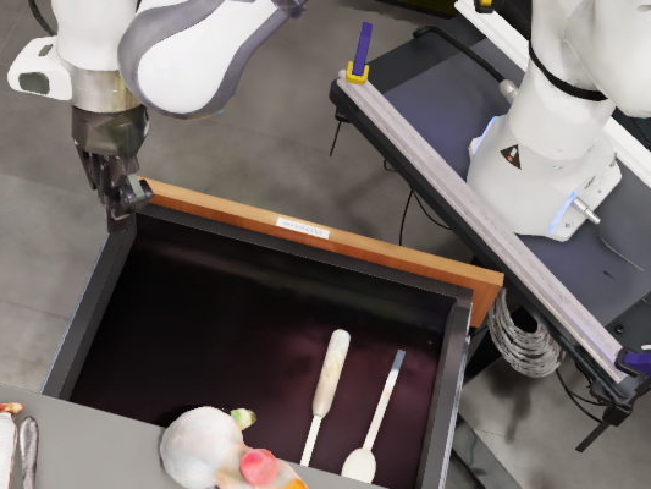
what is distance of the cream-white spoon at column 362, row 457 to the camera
45.7 inches
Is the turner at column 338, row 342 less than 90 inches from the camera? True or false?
true
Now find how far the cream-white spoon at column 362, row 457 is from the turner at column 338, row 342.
5.6 inches
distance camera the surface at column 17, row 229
85.9 inches
